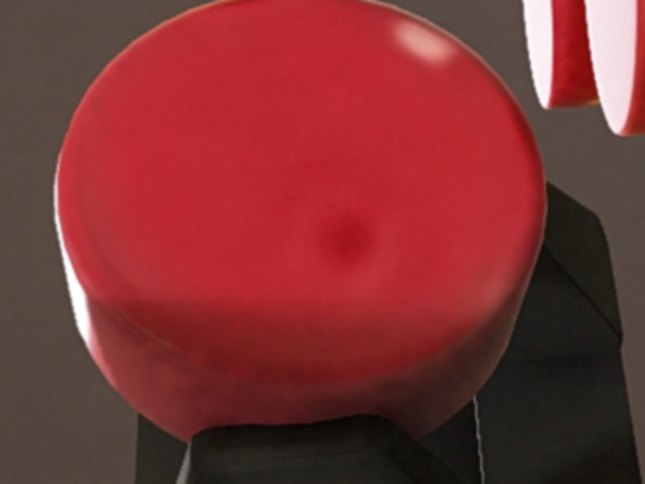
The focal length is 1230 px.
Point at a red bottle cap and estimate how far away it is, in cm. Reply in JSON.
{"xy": [355, 247], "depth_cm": 8.9}
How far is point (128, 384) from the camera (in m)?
0.095
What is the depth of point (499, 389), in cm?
16.8
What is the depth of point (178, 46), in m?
0.098
